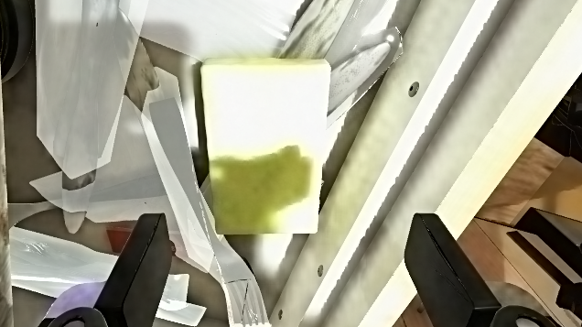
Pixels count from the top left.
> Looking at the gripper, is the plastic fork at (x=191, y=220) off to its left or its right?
left
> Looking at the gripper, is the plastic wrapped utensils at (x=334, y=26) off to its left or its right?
right
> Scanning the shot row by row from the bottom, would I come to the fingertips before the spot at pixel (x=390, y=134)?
yes
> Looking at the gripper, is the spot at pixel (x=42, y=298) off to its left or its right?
left
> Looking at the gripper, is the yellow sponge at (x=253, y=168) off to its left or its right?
left
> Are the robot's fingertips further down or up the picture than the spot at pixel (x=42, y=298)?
up
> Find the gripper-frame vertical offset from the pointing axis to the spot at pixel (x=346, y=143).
2.3 cm down
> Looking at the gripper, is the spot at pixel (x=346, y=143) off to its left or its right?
right
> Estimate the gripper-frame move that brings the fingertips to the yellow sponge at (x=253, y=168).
1.6 cm left / 2.6 cm down / 8.0 cm forward
